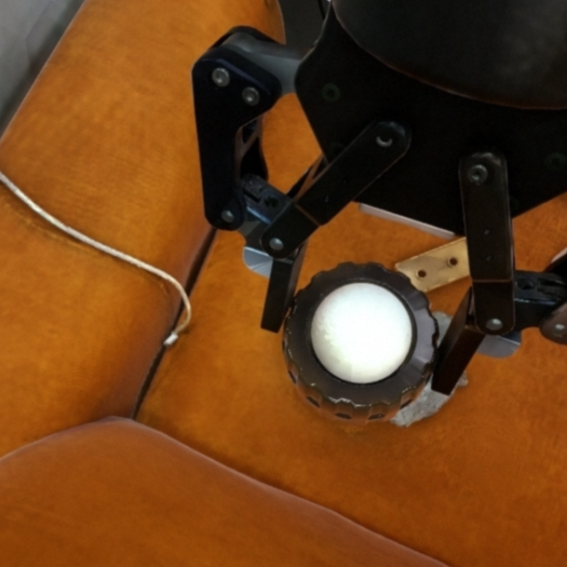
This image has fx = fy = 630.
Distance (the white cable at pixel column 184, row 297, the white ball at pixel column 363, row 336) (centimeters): 44.8
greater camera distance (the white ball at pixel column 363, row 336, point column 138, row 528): point column 138, row 528
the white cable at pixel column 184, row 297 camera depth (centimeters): 64.5
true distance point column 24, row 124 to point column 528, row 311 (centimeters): 52.6
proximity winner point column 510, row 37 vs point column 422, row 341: point column 510, row 37
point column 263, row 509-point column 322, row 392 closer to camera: point column 322, row 392
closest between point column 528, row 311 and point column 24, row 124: point column 528, row 311
